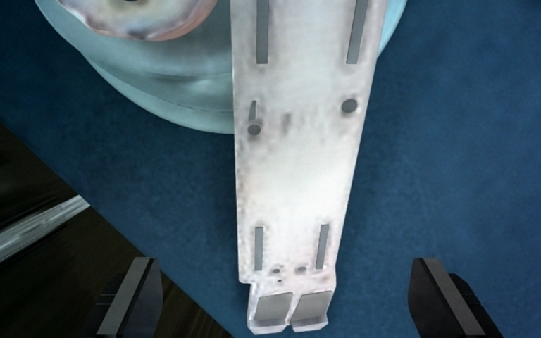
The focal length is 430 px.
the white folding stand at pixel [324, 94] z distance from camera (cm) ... 19
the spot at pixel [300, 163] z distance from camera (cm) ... 22
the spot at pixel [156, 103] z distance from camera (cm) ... 30
